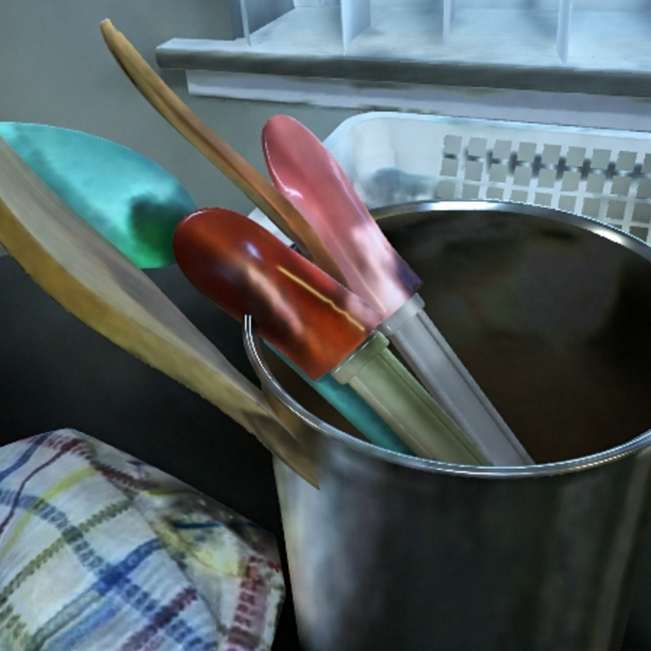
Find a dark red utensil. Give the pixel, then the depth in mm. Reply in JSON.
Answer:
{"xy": [221, 248], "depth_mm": 246}

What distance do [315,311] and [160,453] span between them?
0.710 ft

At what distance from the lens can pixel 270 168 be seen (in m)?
0.273

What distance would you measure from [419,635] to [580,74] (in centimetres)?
41.0

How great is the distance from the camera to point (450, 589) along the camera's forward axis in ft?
0.760

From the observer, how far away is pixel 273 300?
0.824 ft

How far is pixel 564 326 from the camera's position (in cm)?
31.9

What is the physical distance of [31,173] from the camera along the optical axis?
0.227 meters

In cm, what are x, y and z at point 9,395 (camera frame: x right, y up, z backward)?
(-19.5, -4.3, -48.8)

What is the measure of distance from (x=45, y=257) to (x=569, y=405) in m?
0.240

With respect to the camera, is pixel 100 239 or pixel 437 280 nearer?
pixel 100 239

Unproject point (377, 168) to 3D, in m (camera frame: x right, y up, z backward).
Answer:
(0.033, 0.101, -0.522)

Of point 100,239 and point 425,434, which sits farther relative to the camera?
point 425,434

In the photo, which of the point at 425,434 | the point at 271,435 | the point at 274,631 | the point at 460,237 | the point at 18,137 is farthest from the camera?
the point at 274,631

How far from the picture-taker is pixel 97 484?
1.228 feet

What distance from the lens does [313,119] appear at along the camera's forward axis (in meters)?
0.670

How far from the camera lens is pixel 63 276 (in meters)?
0.161

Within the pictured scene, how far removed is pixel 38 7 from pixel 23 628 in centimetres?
60.9
